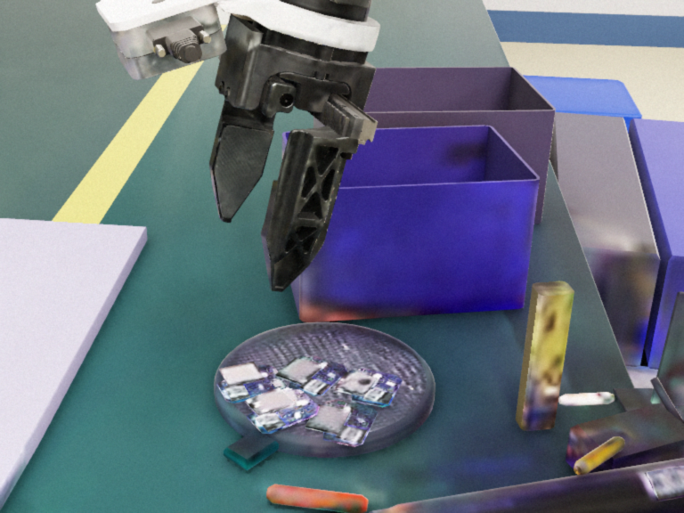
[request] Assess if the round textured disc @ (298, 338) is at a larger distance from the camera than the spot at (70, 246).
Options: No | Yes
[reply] No
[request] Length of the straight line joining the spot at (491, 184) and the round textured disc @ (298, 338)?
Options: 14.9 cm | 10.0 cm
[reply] 14.9 cm
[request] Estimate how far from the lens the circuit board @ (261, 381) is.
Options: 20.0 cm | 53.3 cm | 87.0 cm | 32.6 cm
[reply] 53.3 cm
